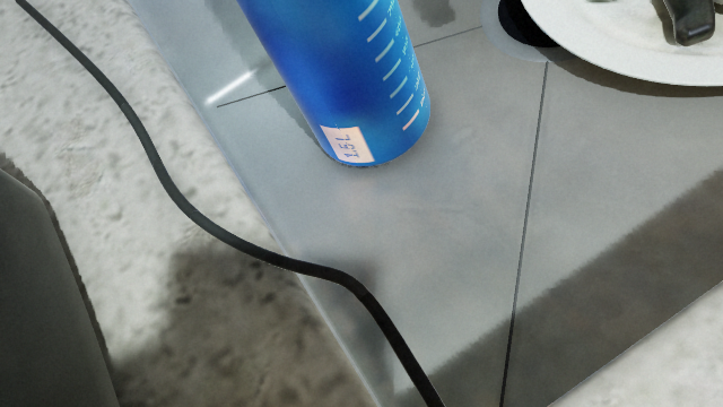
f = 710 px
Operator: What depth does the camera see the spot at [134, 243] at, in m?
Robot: 0.323 meters
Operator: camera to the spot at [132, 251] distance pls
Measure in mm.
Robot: 321 millimeters
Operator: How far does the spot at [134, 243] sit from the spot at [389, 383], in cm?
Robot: 18.2 centimeters
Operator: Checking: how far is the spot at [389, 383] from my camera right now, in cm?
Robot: 42.6 centimeters
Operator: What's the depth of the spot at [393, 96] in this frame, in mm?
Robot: 455 millimeters
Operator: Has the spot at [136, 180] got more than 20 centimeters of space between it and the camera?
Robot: yep
